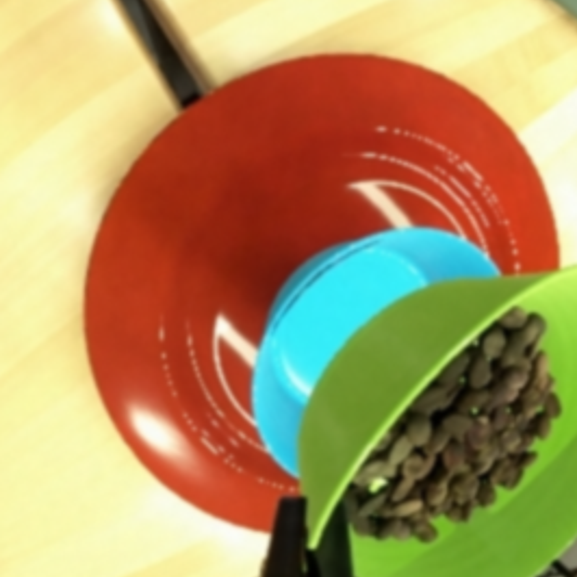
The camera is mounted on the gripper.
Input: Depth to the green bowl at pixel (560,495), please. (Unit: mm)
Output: ~108mm
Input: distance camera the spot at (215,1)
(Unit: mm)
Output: ~150mm
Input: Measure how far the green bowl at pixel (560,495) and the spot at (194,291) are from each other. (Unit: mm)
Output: ~173mm
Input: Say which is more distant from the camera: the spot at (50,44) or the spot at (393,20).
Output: the spot at (393,20)
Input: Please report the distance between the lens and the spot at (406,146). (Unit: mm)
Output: ~171mm
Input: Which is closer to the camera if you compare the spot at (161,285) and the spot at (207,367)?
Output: the spot at (161,285)
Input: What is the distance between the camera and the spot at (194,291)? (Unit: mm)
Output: ~172mm
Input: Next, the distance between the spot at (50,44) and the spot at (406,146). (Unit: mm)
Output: ~180mm
